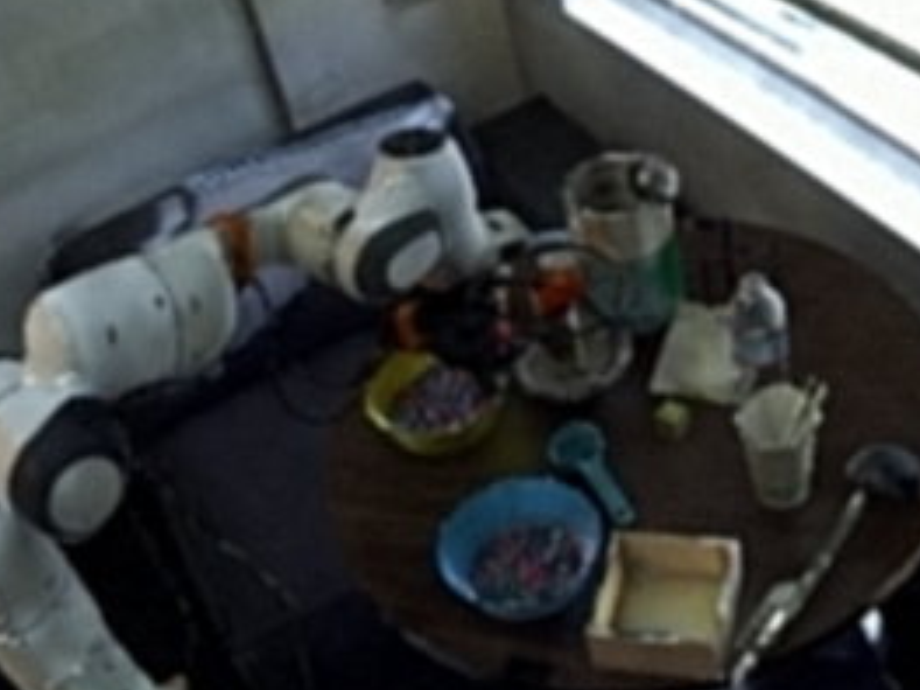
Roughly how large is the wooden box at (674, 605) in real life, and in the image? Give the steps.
Actual size ≈ 14.1 cm
Endpoints: (595, 597), (733, 611)
Apparent size = √((733 − 595)² + (611 − 597)²) = 139 px
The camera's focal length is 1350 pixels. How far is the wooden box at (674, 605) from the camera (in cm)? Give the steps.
Depth = focal length × actual size / apparent size = 1350 × 14.1 / 139 = 136.9 cm
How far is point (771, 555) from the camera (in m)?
1.395
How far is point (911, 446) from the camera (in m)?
1.462
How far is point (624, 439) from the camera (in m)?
1.572
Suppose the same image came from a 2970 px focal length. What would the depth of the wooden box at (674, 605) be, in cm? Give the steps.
Depth = focal length × actual size / apparent size = 2970 × 14.1 / 139 = 301.3 cm
